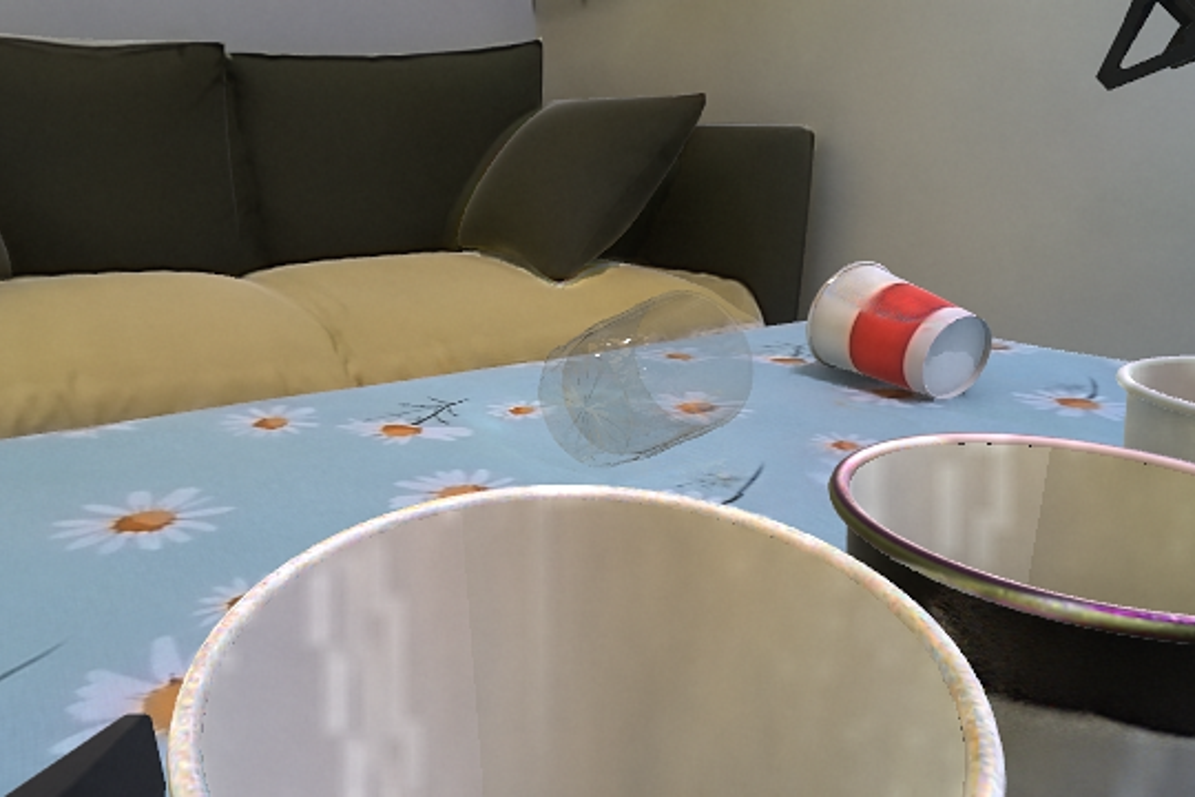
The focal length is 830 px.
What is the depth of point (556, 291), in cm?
110.2
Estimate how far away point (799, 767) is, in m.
0.107
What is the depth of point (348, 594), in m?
0.110
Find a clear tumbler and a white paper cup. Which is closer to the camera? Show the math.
Clear tumbler: at (622, 375), depth ≈ 38.1 cm
White paper cup: at (901, 339), depth ≈ 51.2 cm
Depths: 38.1 < 51.2
Answer: clear tumbler
